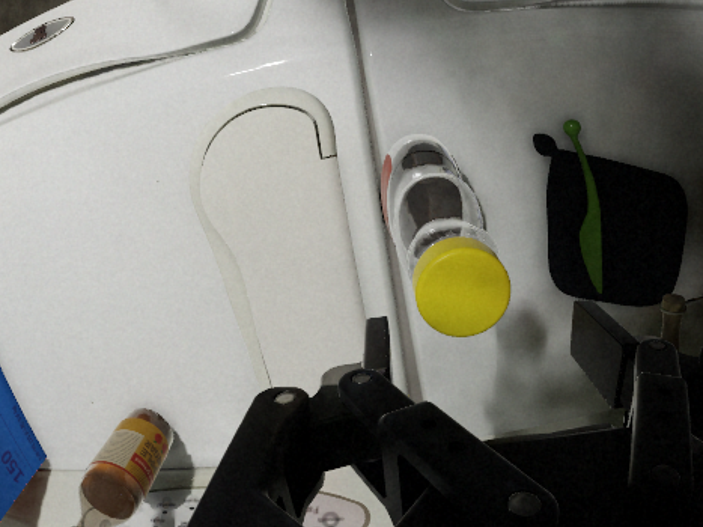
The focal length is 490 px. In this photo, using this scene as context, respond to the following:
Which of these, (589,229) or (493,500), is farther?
(589,229)

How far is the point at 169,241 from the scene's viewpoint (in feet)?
1.463

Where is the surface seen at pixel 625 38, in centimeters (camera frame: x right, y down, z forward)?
(24.4, -21.1, 37.0)

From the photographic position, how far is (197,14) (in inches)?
16.22

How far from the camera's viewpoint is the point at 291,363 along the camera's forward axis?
46.5 centimetres

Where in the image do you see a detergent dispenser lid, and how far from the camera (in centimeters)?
[261,161], 40.7 centimeters

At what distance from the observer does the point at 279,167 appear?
409mm

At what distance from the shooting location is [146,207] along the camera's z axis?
437 millimetres

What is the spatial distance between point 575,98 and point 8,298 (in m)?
0.627

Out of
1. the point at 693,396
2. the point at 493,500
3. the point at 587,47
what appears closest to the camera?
the point at 493,500

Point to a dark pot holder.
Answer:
[652, 250]

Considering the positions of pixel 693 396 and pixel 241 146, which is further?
pixel 241 146

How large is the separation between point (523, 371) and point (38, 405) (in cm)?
57.9

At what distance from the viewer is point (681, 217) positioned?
15.96 inches

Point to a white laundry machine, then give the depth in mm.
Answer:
(209, 6), 412 mm

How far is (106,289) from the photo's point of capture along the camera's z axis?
1.525ft

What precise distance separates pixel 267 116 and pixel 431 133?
139mm

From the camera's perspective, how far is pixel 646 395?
0.282ft

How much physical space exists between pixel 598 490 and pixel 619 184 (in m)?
0.405

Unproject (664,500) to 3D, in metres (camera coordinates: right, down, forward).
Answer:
(0.049, 0.037, 0.060)
